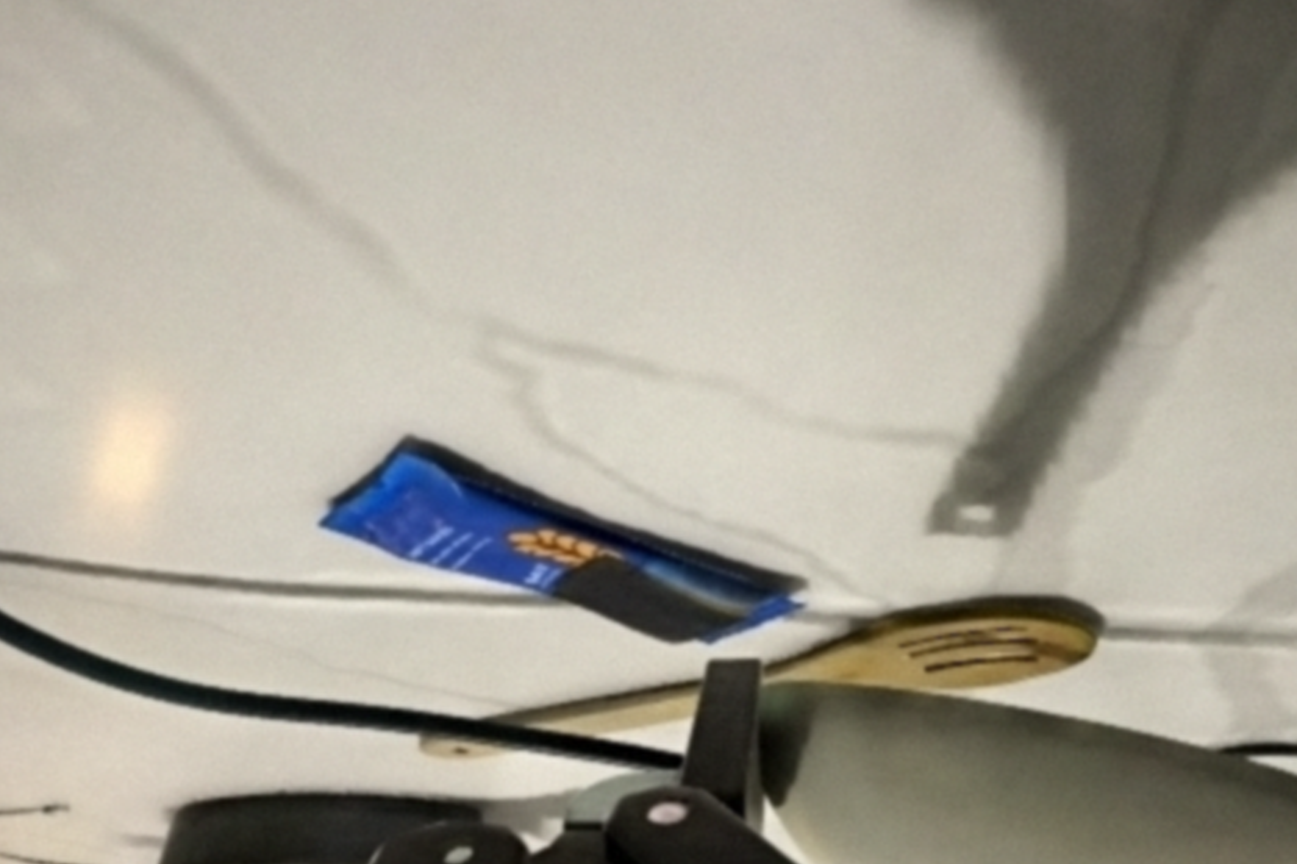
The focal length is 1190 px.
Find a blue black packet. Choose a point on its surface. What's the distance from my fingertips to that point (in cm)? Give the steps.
Where the fingertips would meet: at (1042, 690), depth: about 16.7 cm
Blue black packet: at (587, 559), depth: about 33.2 cm
Ahead = object depth - fingertip depth = 33.2 - 16.7 = 16.5 cm
Right of the fingertips: about -9.0 cm
Down from the fingertips: about -2.5 cm
Total distance = sqrt(ahead^2 + right^2 + down^2) = sqrt(16.5^2 + (-9.0)^2 + (-2.5)^2) = 19.0 cm
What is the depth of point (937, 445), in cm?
28.5
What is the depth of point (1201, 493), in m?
0.304
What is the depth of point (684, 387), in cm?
26.4
